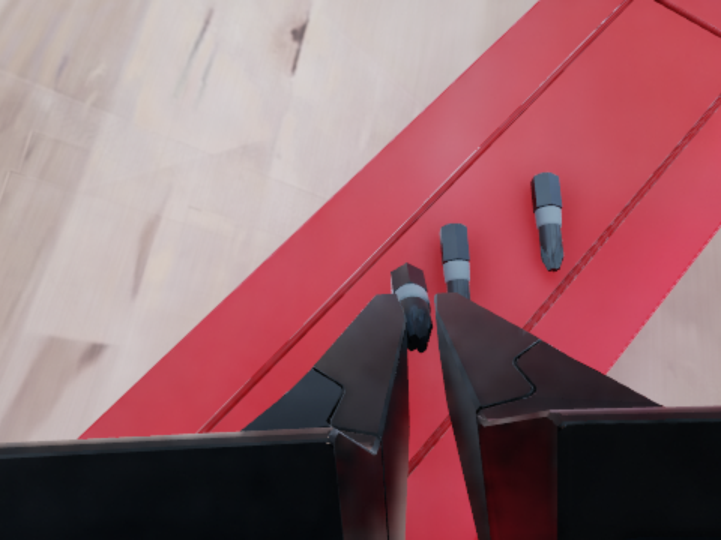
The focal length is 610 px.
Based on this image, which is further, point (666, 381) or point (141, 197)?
point (141, 197)

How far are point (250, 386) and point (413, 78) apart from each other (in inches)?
8.16

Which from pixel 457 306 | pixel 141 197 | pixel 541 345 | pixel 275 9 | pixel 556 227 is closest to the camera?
pixel 541 345

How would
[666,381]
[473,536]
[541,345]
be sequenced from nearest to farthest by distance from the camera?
1. [541,345]
2. [473,536]
3. [666,381]

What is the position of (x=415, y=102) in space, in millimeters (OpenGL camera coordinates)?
(27, 81, -295)

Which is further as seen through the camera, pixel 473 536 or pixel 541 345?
pixel 473 536

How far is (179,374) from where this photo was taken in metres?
0.143

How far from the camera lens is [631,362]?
0.794 feet

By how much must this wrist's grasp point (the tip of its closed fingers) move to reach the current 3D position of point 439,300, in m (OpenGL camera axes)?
(0.004, 0.005, 0.009)

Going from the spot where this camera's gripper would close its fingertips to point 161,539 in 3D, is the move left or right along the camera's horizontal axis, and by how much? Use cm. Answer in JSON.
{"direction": "left", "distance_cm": 2.2}

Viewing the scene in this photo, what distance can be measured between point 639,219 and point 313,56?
0.205 m

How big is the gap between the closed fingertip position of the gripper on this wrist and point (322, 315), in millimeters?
42

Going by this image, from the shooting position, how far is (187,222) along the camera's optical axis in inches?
10.86

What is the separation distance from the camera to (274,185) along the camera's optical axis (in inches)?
11.07

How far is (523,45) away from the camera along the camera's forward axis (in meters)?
0.176

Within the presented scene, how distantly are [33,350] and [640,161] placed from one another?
0.789 ft

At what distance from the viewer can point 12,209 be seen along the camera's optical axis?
28.3 cm

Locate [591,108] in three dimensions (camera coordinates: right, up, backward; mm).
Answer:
(64, 45, -167)

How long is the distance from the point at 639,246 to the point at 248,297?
98mm

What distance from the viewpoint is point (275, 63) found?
0.308 metres

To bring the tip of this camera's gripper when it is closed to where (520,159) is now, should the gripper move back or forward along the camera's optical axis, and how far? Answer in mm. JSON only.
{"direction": "forward", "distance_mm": 52}

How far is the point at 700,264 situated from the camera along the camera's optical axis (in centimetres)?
25.6

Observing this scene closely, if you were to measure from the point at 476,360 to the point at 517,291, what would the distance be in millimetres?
82

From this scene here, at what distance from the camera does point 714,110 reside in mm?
164

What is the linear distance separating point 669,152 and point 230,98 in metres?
0.210

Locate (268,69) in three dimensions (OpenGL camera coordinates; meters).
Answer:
(-0.047, 0.101, -0.307)
